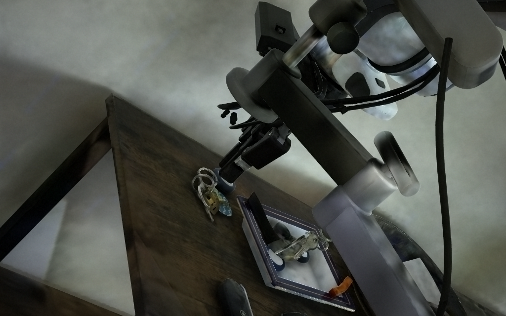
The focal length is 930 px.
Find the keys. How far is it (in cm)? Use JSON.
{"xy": [212, 195], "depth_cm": 114.9}
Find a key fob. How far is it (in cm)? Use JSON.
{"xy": [239, 300], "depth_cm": 101.2}
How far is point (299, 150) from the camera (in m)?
1.306
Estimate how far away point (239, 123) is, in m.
1.249
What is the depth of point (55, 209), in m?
1.285
